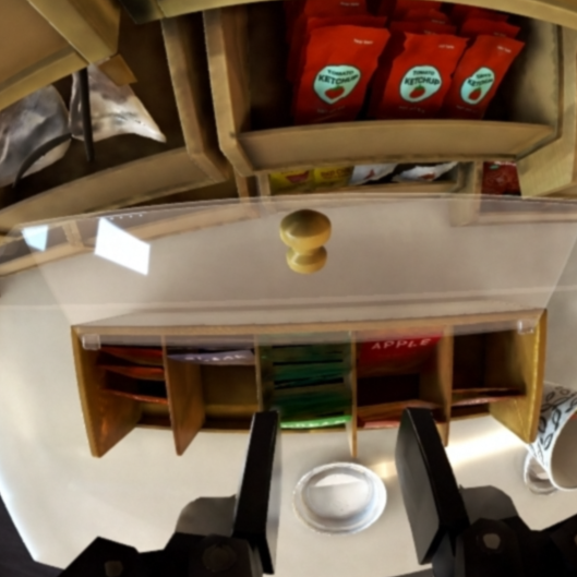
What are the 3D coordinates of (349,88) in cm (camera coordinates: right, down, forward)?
(2.8, -9.6, 15.5)

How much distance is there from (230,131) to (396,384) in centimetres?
26.4

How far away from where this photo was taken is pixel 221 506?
2.56 inches

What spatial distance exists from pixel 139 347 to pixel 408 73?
0.32 meters

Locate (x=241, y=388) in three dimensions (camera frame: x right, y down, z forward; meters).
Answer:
(-0.044, 0.093, 0.328)

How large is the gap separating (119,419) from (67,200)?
205mm

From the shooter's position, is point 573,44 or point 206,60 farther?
point 206,60

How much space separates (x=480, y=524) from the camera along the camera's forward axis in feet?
0.17

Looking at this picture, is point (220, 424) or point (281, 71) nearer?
point (281, 71)

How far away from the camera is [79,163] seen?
196 mm

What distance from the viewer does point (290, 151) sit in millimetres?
169

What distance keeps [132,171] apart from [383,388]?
27.3 centimetres

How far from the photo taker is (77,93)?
0.544ft

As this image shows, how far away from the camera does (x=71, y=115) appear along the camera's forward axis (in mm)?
166

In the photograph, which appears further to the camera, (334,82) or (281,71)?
(281,71)

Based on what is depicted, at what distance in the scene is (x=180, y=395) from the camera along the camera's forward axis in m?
0.27

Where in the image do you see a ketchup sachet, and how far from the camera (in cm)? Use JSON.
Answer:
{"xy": [335, 48], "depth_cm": 13.1}

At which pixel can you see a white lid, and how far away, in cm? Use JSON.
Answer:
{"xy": [332, 495], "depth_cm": 33.2}

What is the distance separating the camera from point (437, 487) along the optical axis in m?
0.06
